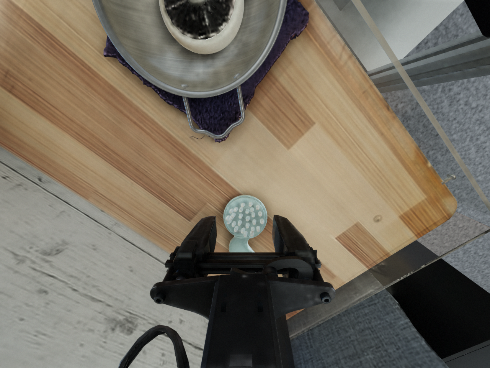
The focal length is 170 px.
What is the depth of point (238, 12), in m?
0.10
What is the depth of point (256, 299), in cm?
7.9
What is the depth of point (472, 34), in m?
0.22
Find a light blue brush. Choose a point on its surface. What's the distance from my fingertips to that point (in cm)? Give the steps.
Where the fingertips would meet: at (244, 226), depth ≈ 15.5 cm
Light blue brush: at (252, 216), depth ≈ 15.4 cm
Forward = object depth − fingertip depth = 15.4 − 15.5 = -0.1 cm
Right of the fingertips ≈ 0.8 cm
Down from the fingertips ≈ -0.8 cm
Straight-line distance = √(forward² + right² + down²) = √((-0.1)² + 0.8² + (-0.8)²) = 1.1 cm
